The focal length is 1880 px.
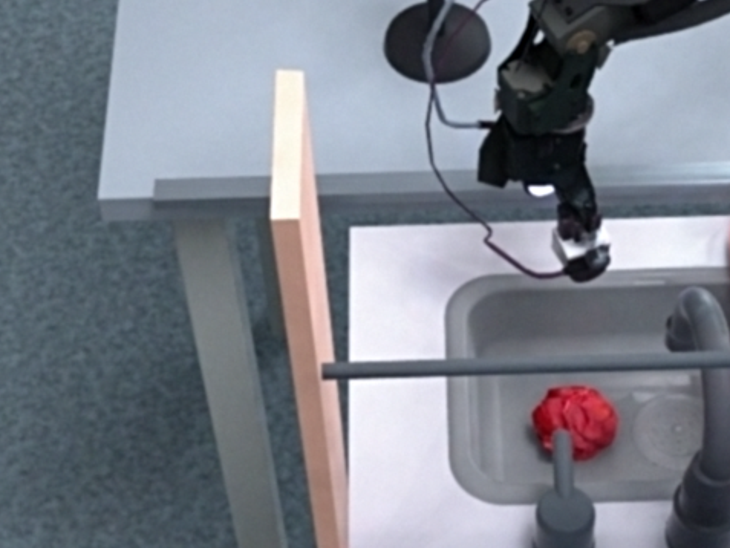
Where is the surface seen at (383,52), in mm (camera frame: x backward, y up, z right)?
(-1394, 162, 14)

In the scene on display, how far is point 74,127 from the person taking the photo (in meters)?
2.401

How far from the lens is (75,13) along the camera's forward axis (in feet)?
8.301

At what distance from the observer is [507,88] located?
108.9cm

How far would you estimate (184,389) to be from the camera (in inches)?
84.21

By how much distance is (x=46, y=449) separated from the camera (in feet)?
6.882

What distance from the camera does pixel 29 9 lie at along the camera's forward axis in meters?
2.538

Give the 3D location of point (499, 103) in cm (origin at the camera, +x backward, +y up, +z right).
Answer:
(-111.1, 10.0, 7.9)

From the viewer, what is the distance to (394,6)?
142.3 cm

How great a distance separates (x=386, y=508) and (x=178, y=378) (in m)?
1.010

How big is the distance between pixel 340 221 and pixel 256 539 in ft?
2.064

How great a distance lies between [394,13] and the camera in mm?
1419

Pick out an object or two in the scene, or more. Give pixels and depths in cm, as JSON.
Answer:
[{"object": "tap knob", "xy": [557, 545], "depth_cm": 111.0}, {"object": "crumpled red ball", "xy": [571, 409], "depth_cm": 123.0}]

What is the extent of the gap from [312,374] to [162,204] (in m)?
0.414
